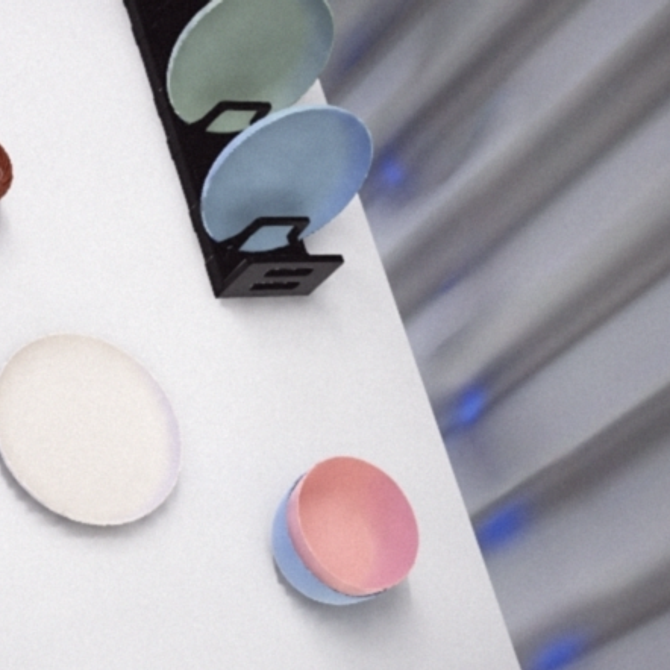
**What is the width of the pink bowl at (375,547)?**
About 0.14 m across.

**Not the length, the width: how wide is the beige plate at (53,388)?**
Probably around 0.20 m.

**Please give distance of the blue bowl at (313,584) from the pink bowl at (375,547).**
They're about 0.11 m apart.

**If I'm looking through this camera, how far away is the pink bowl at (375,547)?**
I'd say 2.05 m.

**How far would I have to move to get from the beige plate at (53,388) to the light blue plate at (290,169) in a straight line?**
roughly 0.37 m

